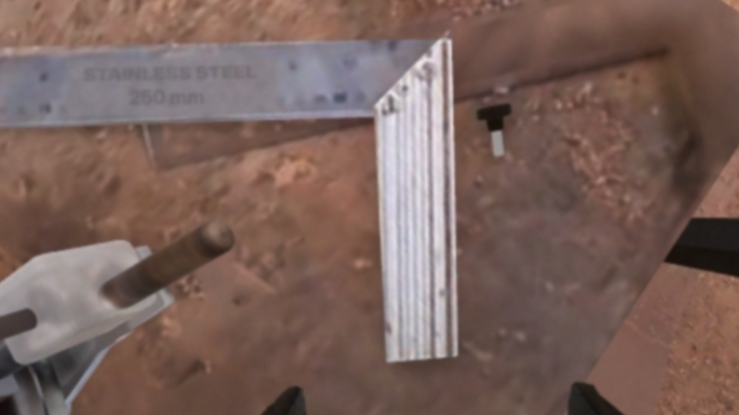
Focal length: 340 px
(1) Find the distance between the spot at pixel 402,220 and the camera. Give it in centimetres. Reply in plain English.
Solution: The spot at pixel 402,220 sits about 15.0 cm away.
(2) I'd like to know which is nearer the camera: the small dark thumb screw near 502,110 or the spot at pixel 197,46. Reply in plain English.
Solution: That's the small dark thumb screw near 502,110.
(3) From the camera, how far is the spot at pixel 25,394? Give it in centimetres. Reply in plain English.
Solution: Somewhere near 13.9 cm.
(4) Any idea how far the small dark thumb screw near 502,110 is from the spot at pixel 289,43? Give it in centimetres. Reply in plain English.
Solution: The distance is about 10.6 cm.
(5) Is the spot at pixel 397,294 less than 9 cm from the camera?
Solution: nope
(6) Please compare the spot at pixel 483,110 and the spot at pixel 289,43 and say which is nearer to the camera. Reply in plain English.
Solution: The spot at pixel 483,110 is nearer the lens.
